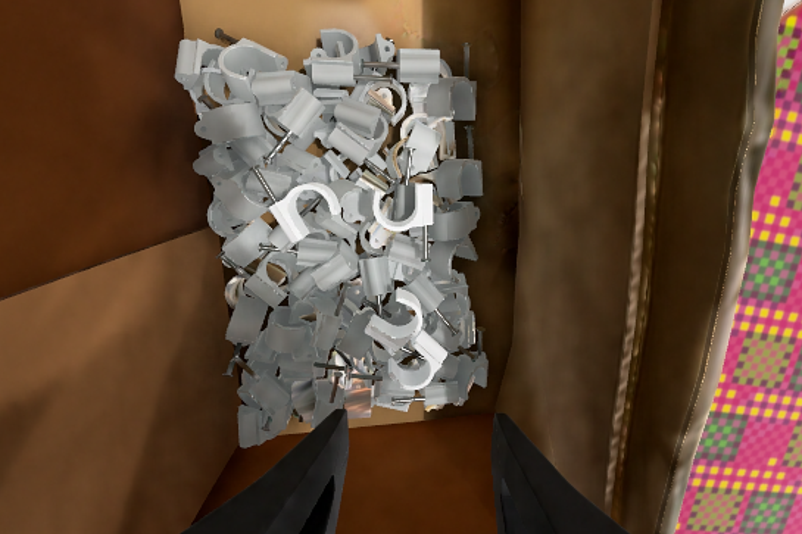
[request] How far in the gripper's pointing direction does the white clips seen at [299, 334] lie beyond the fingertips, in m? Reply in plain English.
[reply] Ignoring sideways offset, the white clips seen at [299, 334] is ahead of the fingertips along the gripper's axis by 0.065 m.
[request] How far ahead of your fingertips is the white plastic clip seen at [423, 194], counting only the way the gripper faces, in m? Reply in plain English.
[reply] The white plastic clip seen at [423, 194] lies ahead of the gripper tips, along the gripper axis, by 0.064 m.
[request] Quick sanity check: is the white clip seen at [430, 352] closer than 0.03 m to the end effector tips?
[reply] No
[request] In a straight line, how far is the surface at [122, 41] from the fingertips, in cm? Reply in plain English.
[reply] The distance from the fingertips to the surface at [122, 41] is 14.8 cm.
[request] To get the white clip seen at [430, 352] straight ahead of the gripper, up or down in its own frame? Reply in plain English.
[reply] In the gripper's frame, the vertical direction toward the white clip seen at [430, 352] is down.
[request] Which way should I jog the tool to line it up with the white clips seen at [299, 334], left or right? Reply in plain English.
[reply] From the hand's current position, the white clips seen at [299, 334] is to the left.
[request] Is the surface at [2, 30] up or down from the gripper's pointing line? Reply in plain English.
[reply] To aim directly at the surface at [2, 30], the end effector must shift, in its own frame, up.
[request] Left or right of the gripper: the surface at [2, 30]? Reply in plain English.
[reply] In the photo, the surface at [2, 30] is found to the left of the gripper.
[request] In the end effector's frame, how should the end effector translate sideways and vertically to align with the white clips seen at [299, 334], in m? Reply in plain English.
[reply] The alignment correction needed for the white clips seen at [299, 334] in the end effector's frame is 0.054 m to the left and 0.012 m down.
